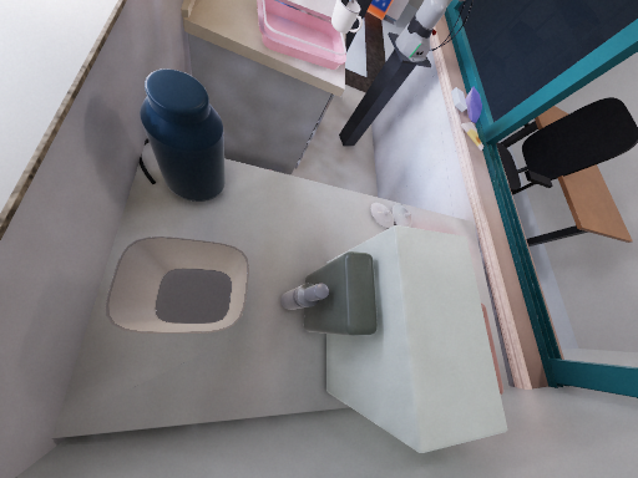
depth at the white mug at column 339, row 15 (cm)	77.4
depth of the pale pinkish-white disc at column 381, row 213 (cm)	85.0
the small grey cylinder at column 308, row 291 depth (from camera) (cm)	49.4
